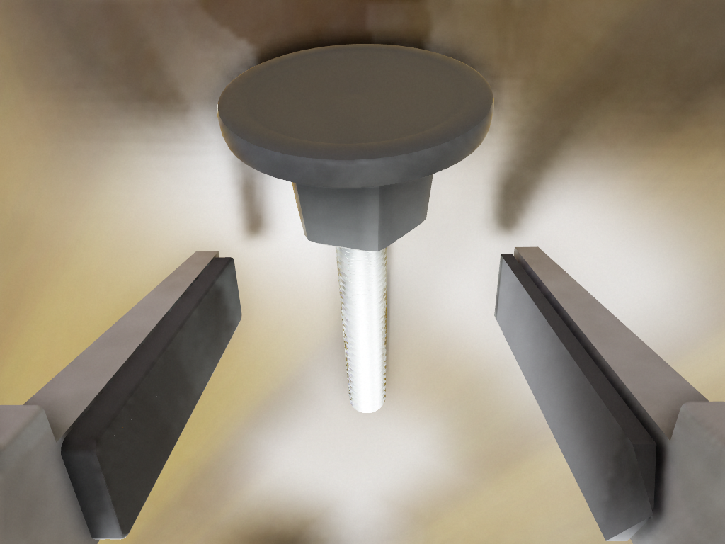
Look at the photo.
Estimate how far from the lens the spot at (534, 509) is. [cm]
15.5 centimetres
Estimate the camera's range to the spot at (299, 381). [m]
0.125 metres
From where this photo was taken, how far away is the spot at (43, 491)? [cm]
3.8 centimetres
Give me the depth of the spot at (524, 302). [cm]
6.7 centimetres
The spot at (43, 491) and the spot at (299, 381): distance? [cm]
8.8 centimetres
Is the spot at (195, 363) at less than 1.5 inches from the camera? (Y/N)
N
